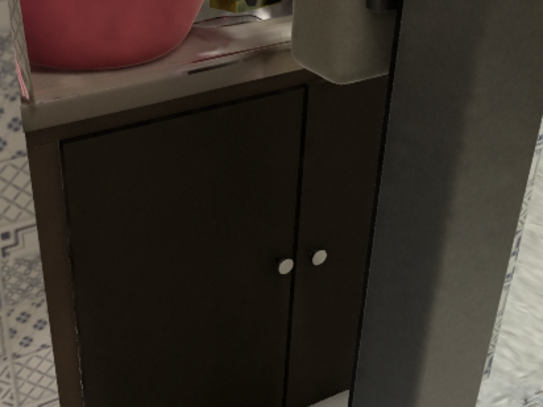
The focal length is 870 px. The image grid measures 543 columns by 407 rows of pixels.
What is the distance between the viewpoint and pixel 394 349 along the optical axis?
935mm

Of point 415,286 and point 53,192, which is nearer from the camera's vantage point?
point 415,286

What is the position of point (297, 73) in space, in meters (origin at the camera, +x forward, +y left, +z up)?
(1.188, -0.034, 0.177)

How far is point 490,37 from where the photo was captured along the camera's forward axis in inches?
28.83

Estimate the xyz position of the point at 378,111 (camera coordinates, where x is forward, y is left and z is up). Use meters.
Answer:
(1.289, -0.156, 0.134)

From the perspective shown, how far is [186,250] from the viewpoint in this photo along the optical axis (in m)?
1.21

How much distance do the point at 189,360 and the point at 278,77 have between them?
45.2 cm

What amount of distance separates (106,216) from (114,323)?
175 mm

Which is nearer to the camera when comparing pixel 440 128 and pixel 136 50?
pixel 440 128

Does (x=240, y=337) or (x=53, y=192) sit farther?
(x=240, y=337)

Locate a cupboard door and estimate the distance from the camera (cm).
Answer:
(150, 299), 121.1 cm

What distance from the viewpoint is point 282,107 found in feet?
3.90

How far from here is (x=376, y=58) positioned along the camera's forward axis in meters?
0.86

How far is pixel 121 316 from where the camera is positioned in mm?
1195

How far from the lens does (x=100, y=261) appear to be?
1.13 metres

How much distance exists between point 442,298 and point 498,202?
0.353 ft

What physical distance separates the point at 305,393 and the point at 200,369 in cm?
24.6

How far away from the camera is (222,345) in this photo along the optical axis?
1336 mm
